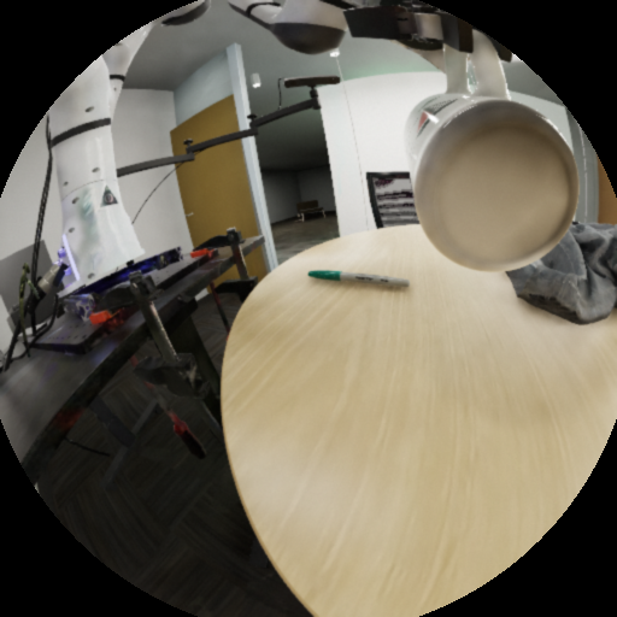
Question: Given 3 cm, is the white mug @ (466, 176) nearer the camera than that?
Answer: no

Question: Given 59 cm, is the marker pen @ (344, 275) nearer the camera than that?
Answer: yes

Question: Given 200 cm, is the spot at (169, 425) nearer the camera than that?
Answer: yes

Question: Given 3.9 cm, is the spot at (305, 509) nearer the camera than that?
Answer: no

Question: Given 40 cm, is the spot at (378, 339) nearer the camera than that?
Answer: yes

